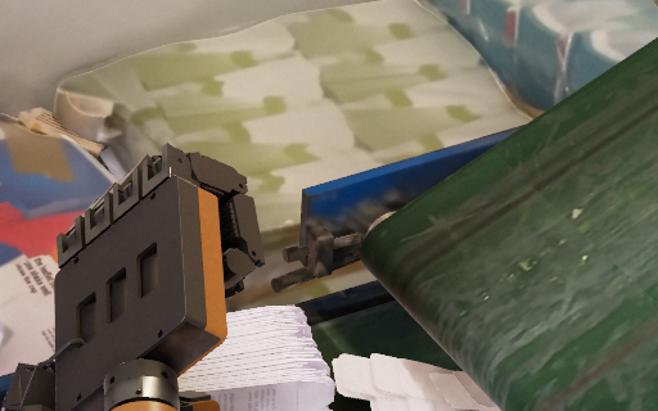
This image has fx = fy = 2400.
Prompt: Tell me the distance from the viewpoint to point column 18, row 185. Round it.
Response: 2.6 meters, roughly.

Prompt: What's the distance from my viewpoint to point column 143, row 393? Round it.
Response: Looks like 1.4 meters.

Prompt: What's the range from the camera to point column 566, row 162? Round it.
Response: Somewhere near 1.9 meters.

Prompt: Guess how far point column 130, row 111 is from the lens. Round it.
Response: It's about 2.7 meters away.

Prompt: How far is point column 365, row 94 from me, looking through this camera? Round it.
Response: Depth: 2.7 meters.

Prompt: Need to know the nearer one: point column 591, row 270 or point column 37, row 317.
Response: Point column 591, row 270.

